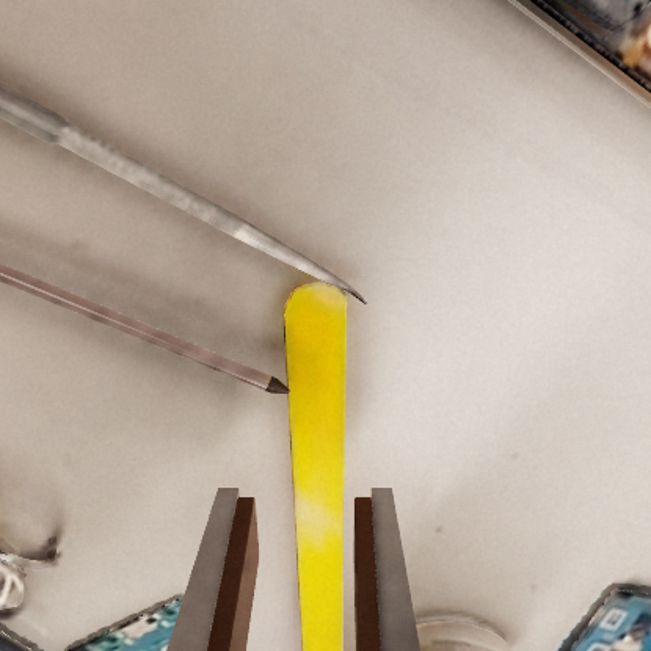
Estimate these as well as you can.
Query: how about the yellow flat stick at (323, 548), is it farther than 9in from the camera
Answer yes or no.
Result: no
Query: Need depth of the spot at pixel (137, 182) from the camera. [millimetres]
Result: around 104mm
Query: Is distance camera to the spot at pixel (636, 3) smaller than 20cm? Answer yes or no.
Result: yes
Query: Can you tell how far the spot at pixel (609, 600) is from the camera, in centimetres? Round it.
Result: around 16cm
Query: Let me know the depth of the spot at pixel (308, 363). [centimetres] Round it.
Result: around 12cm
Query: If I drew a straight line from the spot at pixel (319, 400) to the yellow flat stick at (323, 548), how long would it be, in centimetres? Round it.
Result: around 4cm
